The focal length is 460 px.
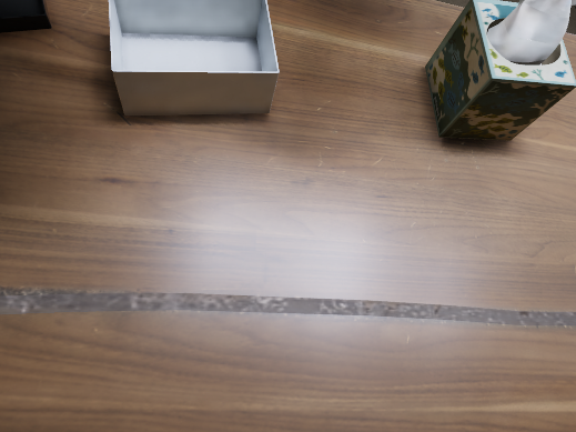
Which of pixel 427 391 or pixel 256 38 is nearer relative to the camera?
pixel 427 391

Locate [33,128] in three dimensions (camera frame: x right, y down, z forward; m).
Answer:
(-0.255, -0.089, 0.505)

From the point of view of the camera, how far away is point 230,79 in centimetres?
48.6

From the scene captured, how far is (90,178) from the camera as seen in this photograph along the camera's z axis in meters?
0.496

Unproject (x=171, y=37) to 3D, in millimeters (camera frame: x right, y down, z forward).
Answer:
(-135, -211, 568)

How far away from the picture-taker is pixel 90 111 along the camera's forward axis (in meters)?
0.521

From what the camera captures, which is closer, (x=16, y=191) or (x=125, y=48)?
(x=16, y=191)

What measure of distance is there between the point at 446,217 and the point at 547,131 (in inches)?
8.94

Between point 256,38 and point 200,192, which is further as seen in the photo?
point 256,38

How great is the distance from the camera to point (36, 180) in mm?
487

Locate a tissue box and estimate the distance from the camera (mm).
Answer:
(499, 111), 534 mm

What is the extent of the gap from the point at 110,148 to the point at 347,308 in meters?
0.300

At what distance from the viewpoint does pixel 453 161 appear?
0.579 metres

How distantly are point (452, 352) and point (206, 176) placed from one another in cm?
33.0

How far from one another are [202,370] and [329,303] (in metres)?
0.139

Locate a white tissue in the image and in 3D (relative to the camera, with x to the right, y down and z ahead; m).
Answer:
(518, 34), at (0.247, -0.194, 0.472)

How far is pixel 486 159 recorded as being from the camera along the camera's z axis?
23.20 inches

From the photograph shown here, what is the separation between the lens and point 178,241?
0.488 metres

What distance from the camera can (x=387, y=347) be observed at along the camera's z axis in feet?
1.585
